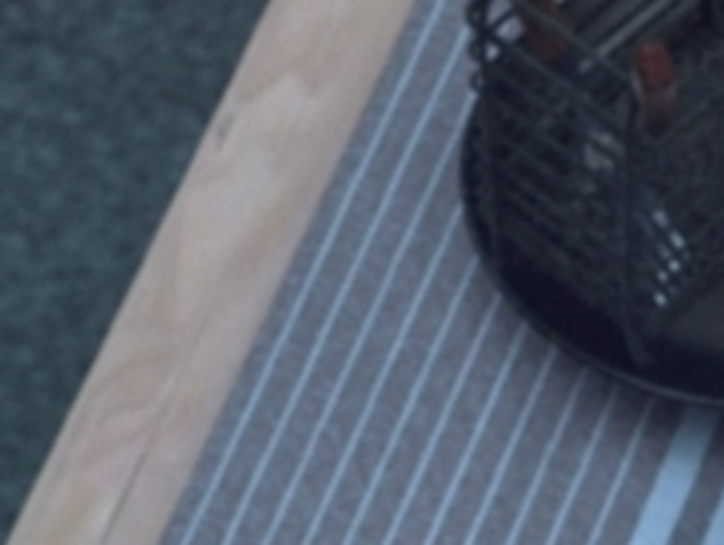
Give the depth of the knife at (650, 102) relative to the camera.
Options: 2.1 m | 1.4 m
2.1 m
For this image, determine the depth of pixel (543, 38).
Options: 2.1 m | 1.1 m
2.1 m
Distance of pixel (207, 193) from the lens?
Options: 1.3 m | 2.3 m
2.3 m
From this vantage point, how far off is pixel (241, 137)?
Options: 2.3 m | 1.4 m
2.3 m
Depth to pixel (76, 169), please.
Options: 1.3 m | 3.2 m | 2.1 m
3.2 m
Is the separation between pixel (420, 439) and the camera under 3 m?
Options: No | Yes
Yes
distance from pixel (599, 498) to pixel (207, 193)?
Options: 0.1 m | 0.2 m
0.2 m
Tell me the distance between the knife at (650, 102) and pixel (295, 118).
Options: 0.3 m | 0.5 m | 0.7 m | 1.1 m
0.3 m
